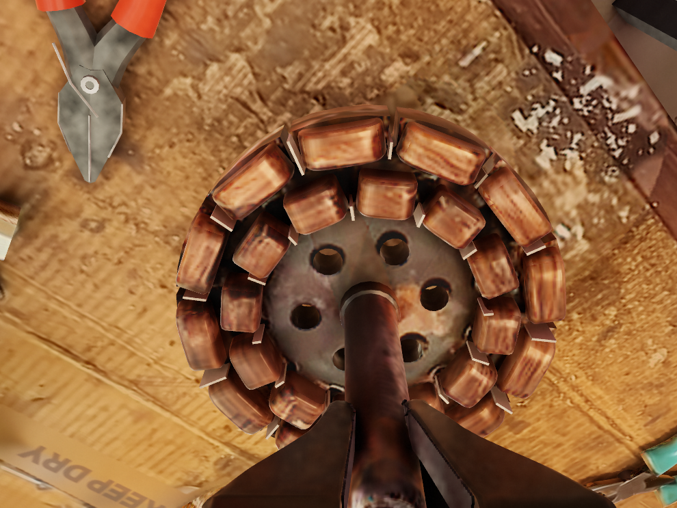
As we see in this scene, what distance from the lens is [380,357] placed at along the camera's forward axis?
0.174 metres

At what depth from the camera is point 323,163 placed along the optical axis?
0.614 ft

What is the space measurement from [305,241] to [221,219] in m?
0.028

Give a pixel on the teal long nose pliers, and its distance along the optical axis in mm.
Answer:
[667, 491], 409 mm

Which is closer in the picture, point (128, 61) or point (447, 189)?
point (447, 189)

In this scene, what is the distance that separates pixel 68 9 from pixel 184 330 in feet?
0.383

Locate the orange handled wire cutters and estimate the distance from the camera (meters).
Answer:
(89, 113), 0.239 meters

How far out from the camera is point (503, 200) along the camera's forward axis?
192 millimetres

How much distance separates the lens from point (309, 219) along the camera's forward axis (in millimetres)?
191

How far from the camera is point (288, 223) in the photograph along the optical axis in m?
0.204

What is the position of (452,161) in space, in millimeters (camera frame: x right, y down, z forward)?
(33, -27, 187)

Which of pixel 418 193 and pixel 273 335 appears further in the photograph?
pixel 273 335

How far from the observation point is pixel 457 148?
185 mm

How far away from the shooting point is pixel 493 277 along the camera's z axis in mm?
199

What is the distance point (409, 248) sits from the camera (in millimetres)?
208

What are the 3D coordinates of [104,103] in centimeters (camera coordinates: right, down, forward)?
(-8.6, -5.5, 23.8)

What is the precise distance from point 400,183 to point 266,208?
0.143ft

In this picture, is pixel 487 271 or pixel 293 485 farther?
pixel 487 271

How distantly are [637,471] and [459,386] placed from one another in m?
0.257
